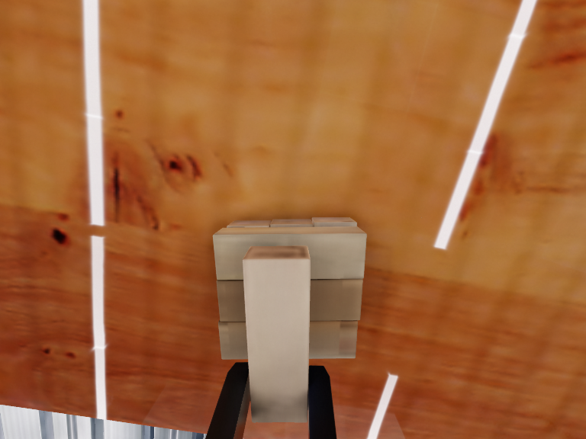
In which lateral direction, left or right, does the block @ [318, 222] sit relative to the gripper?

right

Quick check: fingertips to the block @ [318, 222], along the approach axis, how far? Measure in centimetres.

3 cm

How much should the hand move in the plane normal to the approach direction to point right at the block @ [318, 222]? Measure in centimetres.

right by 2 cm and up by 7 cm

